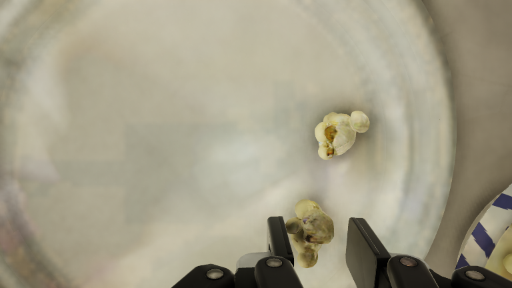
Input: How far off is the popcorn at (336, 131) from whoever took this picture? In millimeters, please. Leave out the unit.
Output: 170
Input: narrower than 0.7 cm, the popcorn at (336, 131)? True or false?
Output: False.
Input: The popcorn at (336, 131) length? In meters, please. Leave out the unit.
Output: 0.025
